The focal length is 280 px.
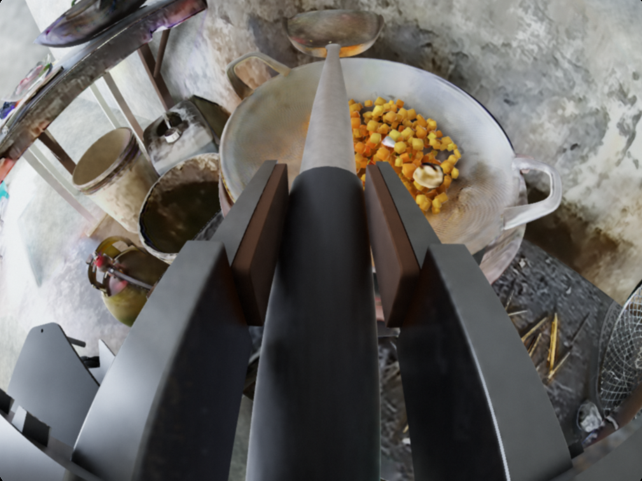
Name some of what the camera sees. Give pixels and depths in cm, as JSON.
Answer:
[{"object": "wire mesh skimmer", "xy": [609, 340], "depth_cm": 22.0}, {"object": "beige bucket", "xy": [112, 186], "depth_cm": 74.6}]

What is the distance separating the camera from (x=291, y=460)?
0.035 metres

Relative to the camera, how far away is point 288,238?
0.066m

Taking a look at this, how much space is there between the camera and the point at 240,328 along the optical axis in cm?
4.4

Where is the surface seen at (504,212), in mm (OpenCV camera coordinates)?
(135, -21, 171)

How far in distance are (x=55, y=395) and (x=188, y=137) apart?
90.2cm

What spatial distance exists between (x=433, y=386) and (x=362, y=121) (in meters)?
0.323

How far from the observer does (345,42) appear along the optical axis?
0.720 ft

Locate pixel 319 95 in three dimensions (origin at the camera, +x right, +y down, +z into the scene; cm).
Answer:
(-0.1, -7.0, 12.0)

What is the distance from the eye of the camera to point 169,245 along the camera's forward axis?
0.718 metres

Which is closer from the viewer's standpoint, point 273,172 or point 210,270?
point 210,270

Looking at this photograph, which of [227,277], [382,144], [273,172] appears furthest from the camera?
[382,144]

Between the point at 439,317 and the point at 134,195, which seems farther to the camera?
the point at 134,195

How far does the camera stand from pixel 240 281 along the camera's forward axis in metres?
0.042

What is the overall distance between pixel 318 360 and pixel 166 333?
1.14 inches

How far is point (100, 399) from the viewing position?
0.017 metres

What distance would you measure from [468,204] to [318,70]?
0.228 meters

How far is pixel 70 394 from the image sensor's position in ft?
1.294
